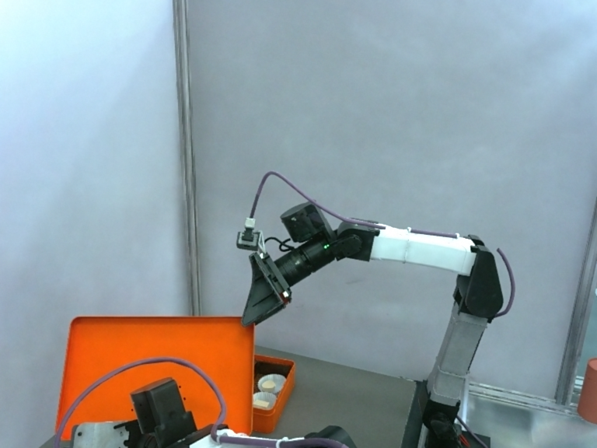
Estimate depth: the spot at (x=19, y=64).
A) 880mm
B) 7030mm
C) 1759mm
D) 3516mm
A)

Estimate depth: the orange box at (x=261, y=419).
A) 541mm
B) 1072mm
B)

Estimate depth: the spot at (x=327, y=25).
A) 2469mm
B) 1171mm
B)

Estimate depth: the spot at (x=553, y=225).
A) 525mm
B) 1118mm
B)

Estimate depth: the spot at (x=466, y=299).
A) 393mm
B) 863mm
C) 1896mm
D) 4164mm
B)

